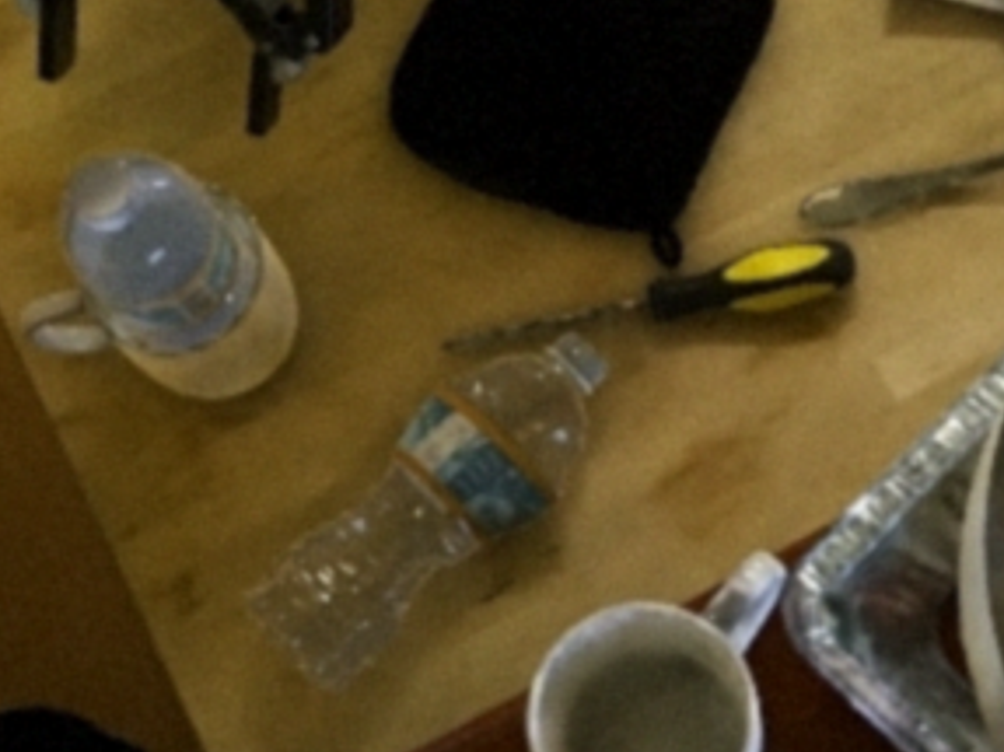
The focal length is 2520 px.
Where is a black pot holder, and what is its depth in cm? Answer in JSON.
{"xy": [578, 15], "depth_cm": 124.2}
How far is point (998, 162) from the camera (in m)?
1.21
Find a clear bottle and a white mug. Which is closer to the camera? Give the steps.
Clear bottle: at (508, 431), depth ≈ 114.5 cm
White mug: at (620, 732), depth ≈ 98.6 cm
Comparison: 98.6 < 114.5
Answer: white mug
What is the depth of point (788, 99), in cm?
123.7
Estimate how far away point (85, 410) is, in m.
1.20
